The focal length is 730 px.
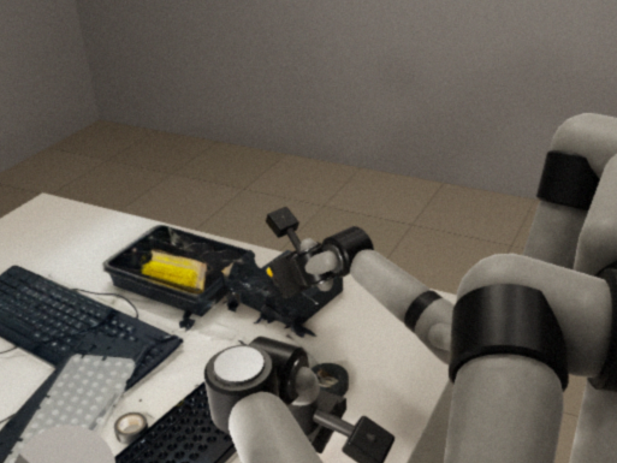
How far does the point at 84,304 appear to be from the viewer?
135.6 centimetres

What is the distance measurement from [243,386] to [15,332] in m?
0.82

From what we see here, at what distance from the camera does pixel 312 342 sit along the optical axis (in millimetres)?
1268

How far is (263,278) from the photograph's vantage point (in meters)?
1.35

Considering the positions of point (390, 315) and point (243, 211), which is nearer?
point (390, 315)

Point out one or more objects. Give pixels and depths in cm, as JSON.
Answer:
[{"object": "black keyboard", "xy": [37, 316], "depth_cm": 133.3}, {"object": "black tray", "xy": [137, 256], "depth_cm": 145.9}]

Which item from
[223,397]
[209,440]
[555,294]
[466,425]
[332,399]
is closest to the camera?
[466,425]

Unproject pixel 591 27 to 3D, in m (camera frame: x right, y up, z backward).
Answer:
(1.055, 0.763, -2.731)

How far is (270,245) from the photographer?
2935 millimetres

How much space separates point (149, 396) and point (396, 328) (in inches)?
17.20

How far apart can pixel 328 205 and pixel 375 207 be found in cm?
20.6

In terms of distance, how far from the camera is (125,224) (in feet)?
5.40

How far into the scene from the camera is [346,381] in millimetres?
1152

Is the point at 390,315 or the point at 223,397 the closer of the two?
the point at 223,397

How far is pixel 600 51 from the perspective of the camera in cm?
275.7

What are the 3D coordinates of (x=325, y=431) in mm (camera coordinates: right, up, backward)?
(18, -216, -790)

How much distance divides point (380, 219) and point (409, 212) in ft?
0.45

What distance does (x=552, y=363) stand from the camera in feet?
1.72
